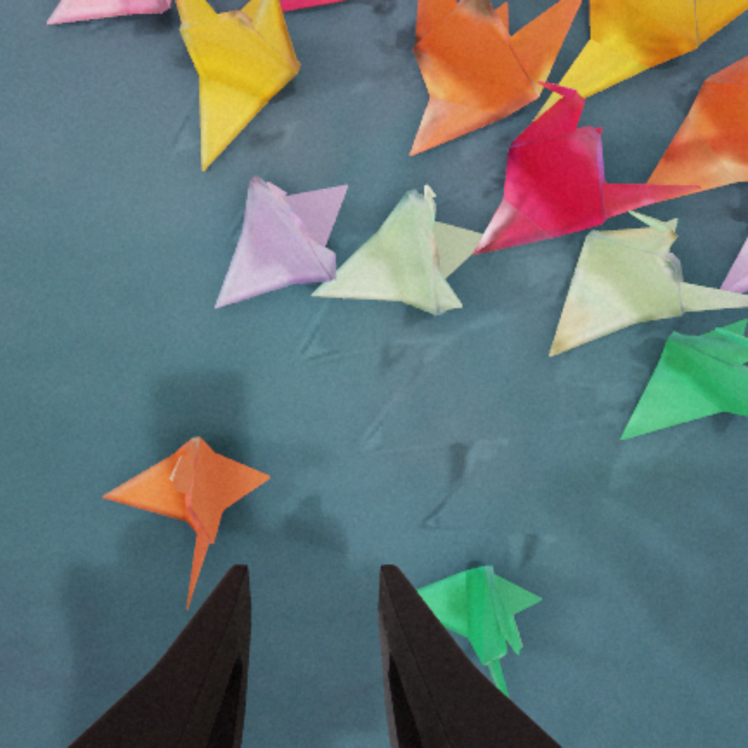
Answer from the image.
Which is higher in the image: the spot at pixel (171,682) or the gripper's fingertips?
The gripper's fingertips

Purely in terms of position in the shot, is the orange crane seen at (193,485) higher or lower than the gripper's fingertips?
Higher

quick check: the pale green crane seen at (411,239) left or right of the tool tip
Right

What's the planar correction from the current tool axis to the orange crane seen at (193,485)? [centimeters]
Left: 3.7 centimetres, down: 1.7 centimetres

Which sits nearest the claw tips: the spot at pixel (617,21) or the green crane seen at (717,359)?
The green crane seen at (717,359)

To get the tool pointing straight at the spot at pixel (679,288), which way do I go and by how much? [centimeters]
Right: 10.6 centimetres, up: 4.0 centimetres

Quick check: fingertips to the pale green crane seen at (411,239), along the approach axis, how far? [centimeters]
9.2 centimetres

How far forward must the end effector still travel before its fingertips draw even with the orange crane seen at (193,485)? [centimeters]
5.6 centimetres

